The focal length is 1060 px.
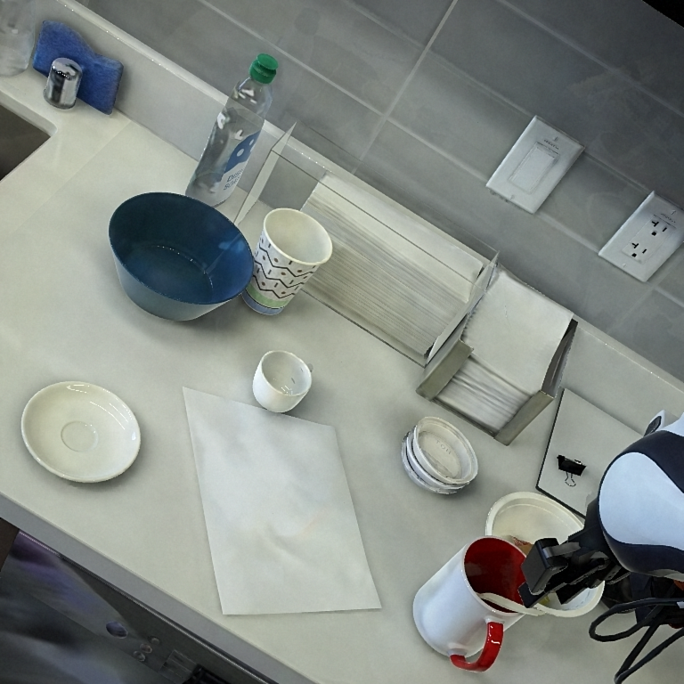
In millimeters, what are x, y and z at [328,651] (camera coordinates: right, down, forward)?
(-14, 309, 1057)

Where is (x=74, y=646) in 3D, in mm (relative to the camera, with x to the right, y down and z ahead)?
(-288, 328, 1141)

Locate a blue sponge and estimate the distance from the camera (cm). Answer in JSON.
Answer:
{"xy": [93, 91], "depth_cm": 139.8}

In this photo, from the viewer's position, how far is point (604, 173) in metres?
1.272

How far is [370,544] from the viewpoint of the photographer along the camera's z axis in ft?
3.812

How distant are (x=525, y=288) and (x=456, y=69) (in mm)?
294

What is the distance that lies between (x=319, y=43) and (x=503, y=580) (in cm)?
67.1

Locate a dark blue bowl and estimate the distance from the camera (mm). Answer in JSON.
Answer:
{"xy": [159, 270], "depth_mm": 1279}

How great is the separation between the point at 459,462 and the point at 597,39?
51.2 centimetres

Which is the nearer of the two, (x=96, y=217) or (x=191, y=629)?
(x=191, y=629)

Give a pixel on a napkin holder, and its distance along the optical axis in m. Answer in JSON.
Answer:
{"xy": [515, 426], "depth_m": 1.320}

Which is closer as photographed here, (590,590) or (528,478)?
(590,590)

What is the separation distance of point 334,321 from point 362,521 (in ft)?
0.952

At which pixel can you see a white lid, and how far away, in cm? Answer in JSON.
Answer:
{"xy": [449, 465], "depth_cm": 125.7}

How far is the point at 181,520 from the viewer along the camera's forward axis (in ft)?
3.539

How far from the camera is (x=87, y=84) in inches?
54.89

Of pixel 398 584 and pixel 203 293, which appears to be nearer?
pixel 398 584

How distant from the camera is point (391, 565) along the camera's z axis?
1.156 meters

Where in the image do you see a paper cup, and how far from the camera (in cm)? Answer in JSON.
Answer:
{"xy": [289, 262], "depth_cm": 122.7}

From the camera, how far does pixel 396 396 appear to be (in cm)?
132.1

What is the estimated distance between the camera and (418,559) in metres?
1.177

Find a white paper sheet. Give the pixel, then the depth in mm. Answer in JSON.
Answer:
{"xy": [293, 565], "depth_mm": 1100}

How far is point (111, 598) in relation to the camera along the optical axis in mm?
1057
